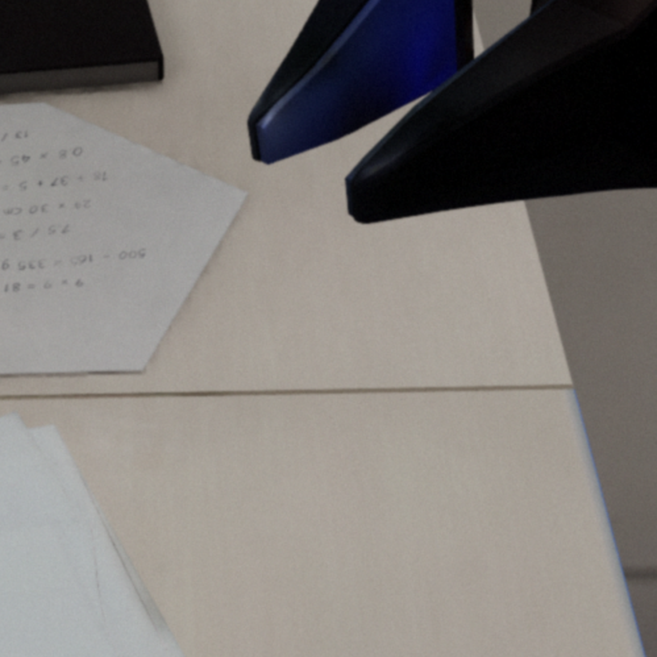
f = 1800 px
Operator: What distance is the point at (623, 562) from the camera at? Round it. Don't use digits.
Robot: one hundred sixty-three centimetres
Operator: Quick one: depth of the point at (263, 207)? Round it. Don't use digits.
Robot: seventy-nine centimetres
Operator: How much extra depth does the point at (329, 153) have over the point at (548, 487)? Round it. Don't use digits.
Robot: fifteen centimetres
